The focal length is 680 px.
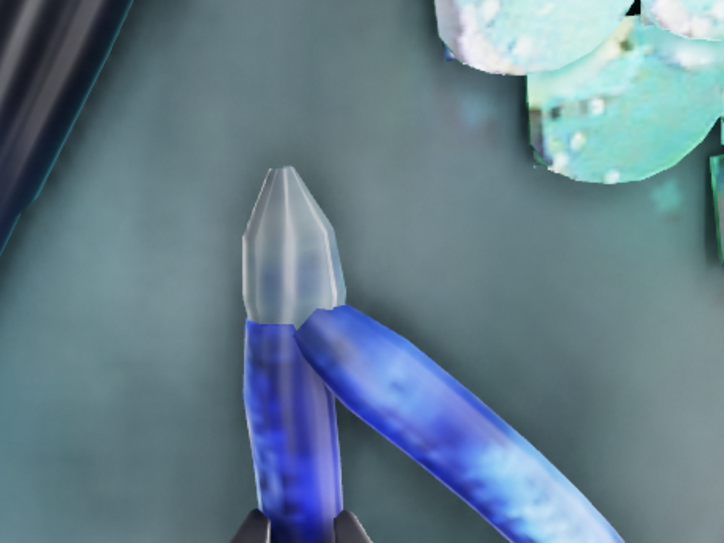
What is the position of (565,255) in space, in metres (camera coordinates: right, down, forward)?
(0.032, -0.003, 0.112)

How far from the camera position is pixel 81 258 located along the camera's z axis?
0.105 meters

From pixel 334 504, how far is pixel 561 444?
1.83 inches

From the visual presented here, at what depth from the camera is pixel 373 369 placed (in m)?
0.092

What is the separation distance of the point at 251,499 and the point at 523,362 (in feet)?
0.181

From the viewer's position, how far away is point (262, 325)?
0.299ft

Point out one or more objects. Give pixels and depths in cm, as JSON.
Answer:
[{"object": "blue handled pliers", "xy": [280, 362], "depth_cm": 9.2}]

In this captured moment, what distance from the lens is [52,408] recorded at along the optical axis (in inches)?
4.52

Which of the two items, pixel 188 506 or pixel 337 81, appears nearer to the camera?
pixel 337 81

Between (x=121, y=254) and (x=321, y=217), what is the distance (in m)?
0.037

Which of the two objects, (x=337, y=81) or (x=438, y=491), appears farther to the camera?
(x=438, y=491)

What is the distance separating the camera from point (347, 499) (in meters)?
0.127

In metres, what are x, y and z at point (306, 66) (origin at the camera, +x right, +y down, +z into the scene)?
(-0.008, -0.029, 0.097)

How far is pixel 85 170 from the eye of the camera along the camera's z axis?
100mm

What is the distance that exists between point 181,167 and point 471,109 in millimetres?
44

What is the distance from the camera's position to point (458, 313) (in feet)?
0.375

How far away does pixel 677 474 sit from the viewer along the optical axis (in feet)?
0.430

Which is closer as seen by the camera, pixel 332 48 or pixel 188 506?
pixel 332 48
